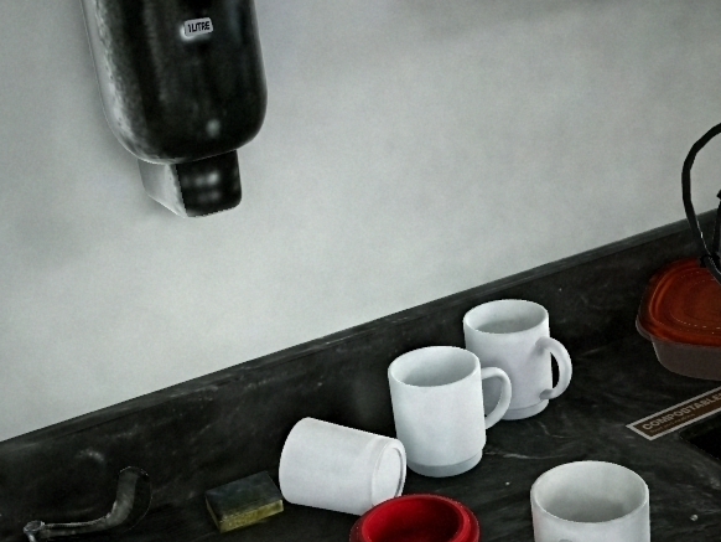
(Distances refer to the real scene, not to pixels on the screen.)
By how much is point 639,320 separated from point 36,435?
562 millimetres

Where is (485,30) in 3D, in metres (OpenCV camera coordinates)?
(0.112, -0.217, 1.037)

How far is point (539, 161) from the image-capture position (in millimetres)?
1106

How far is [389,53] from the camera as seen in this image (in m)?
1.000

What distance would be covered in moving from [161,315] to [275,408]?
0.134 metres

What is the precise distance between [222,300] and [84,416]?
150 millimetres

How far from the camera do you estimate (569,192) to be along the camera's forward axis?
44.59 inches

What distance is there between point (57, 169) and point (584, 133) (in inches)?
20.05

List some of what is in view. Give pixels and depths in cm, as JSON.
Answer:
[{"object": "container", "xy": [672, 360], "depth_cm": 108.7}, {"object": "white cup", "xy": [356, 458], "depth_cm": 91.5}, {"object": "wall dispenser", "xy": [141, 16], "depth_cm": 78.2}, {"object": "white mug", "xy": [440, 448], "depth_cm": 96.7}]

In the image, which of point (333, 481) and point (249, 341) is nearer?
point (333, 481)

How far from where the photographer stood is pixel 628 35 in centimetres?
111.2

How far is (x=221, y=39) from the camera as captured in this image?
0.804m

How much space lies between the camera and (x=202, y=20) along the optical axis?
79.1cm

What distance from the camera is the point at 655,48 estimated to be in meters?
1.132

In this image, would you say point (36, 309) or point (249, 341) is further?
point (249, 341)

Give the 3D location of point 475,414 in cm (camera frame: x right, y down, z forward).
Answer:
(9.7, 12.1, 97.0)

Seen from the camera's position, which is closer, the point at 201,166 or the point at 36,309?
the point at 201,166

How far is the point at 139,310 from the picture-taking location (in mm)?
961
